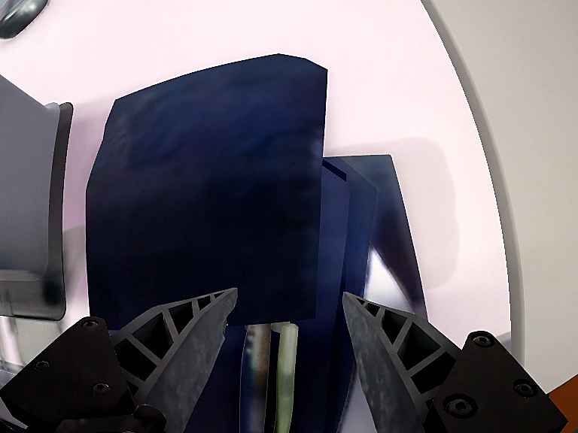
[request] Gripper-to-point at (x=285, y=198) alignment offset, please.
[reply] Lining the jaws up with the point at (x=285, y=198) requires a translation of 0.4 centimeters to the left and 3.2 centimeters up.
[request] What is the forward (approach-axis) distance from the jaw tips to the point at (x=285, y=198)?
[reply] The forward distance from the fingertips along the gripper's pointing direction to the point at (x=285, y=198) is 4.7 centimeters.
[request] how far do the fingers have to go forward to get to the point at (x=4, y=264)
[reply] The approach depth from the fingertips to the point at (x=4, y=264) is about 0.6 centimeters.
